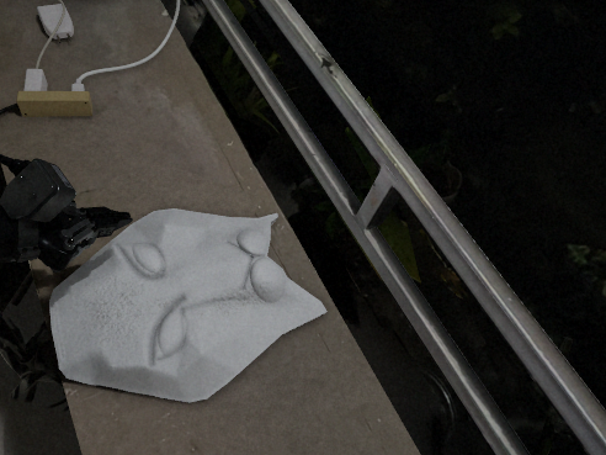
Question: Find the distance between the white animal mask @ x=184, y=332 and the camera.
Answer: 56.4 centimetres

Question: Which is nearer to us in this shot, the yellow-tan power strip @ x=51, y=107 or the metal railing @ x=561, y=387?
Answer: The metal railing

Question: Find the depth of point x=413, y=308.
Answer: 57.4 centimetres

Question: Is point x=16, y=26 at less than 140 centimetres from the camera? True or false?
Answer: True

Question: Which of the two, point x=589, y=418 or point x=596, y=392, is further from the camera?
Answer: Point x=596, y=392

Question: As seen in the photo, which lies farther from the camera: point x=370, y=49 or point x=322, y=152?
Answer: Point x=370, y=49

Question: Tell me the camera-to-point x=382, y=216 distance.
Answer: 58.7 centimetres

